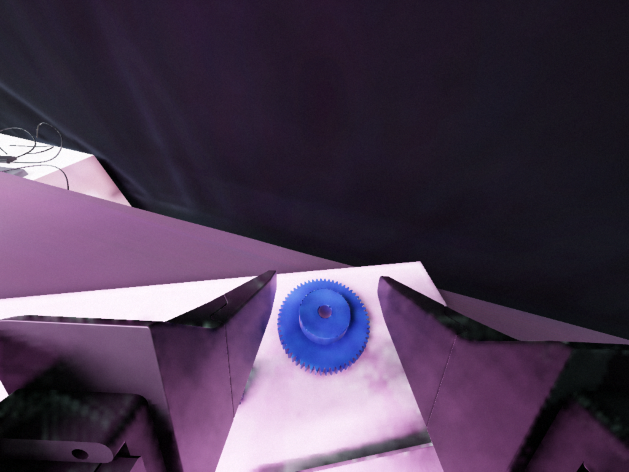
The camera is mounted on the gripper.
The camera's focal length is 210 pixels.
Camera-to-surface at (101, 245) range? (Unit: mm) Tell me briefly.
195 millimetres.
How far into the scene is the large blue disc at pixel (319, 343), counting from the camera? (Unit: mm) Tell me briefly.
Roughly 129 millimetres.
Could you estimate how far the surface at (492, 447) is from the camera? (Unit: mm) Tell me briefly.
Looks like 46 millimetres.
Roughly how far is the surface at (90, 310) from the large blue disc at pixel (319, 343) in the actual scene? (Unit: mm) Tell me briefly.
About 163 millimetres apart.
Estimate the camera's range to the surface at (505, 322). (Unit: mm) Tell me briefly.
Estimated at 161 millimetres.
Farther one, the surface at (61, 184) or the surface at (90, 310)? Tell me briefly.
That's the surface at (61, 184).
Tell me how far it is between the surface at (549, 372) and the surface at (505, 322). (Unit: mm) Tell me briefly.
171 millimetres
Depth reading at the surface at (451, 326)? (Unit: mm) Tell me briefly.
Around 60 millimetres.
